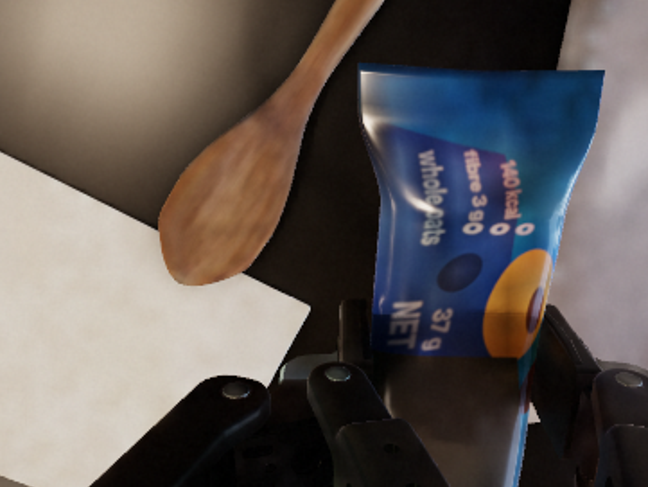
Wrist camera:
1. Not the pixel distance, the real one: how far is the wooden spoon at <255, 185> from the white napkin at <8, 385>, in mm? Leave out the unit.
161
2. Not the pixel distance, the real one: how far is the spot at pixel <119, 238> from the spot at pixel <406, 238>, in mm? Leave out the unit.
188
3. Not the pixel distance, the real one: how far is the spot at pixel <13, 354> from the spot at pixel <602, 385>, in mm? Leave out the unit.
282
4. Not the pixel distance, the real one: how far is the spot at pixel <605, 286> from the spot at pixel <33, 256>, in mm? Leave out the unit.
254
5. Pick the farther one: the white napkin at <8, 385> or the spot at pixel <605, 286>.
white napkin at <8, 385>
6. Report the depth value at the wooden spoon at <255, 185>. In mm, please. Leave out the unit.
282
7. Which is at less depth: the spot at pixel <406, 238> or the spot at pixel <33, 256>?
spot at pixel <406, 238>
